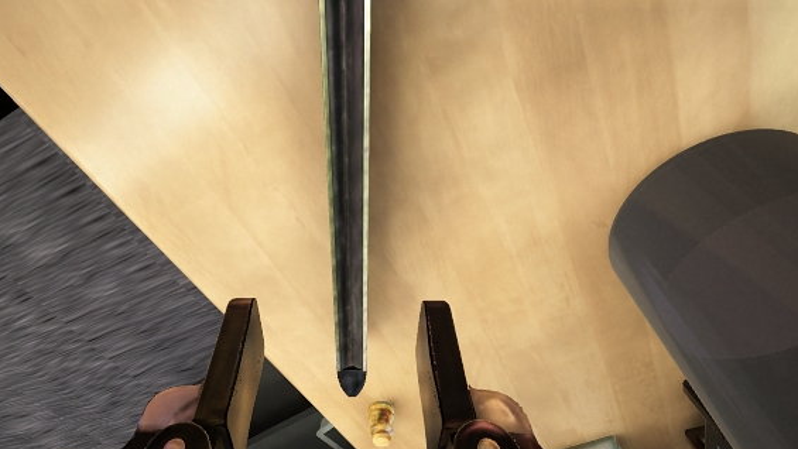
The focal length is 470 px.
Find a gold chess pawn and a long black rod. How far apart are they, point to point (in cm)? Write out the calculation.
Gold chess pawn: at (380, 438), depth ≈ 29.4 cm
Long black rod: at (350, 55), depth ≈ 13.9 cm
Gap in the image plane ≈ 17.4 cm
Depth gap = 29.4 − 13.9 = 15.5 cm
Distance = √(gap in the image plane² + depth gap²) = √(17.4² + 15.5²) = 23.3 cm
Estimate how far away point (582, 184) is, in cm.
21.1
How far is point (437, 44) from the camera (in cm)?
17.6
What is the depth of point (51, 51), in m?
0.178
